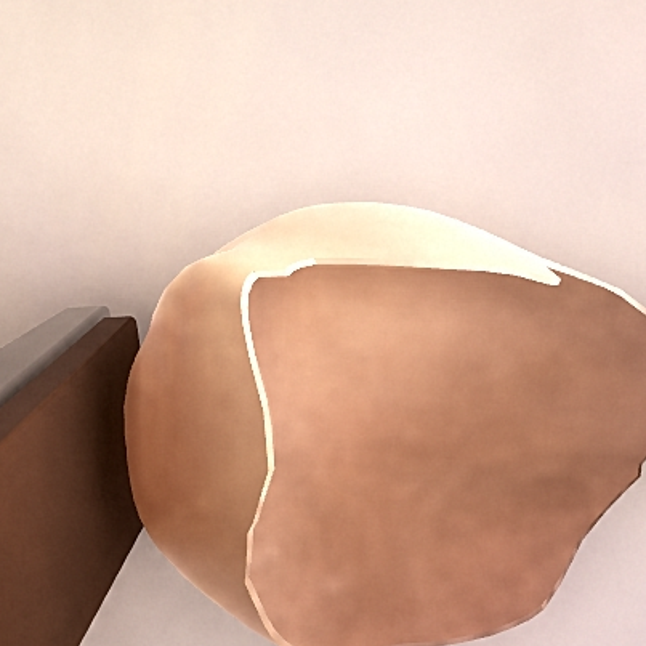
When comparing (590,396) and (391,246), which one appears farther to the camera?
(590,396)

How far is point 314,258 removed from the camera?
7.2 centimetres

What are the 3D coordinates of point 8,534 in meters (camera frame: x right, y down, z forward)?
(-0.021, 0.014, 0.064)

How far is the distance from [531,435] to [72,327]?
0.048 m

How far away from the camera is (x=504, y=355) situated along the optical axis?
3.95 inches

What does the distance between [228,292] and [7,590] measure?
2.5cm

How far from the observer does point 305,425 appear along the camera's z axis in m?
0.110

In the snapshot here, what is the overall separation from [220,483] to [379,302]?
4.3cm

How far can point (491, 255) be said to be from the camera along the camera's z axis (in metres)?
0.075

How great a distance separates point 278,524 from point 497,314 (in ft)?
0.108

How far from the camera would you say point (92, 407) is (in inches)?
3.23

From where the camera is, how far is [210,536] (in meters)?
0.069

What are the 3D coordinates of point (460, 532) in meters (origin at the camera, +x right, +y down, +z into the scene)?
(0.015, 0.022, 0.097)

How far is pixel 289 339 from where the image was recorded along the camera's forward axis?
11.0 cm

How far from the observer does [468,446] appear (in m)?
0.103

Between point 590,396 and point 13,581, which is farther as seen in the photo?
point 590,396

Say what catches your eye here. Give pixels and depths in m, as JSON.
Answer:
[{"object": "cracked empty eggshell", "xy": [332, 363], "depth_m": 0.109}]
